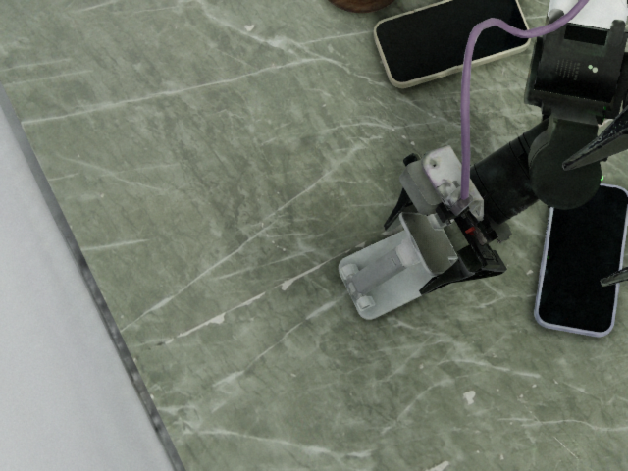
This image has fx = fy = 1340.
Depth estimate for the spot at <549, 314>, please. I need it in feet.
4 feet
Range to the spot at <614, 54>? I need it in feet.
4 feet
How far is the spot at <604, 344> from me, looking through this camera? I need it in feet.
4 feet
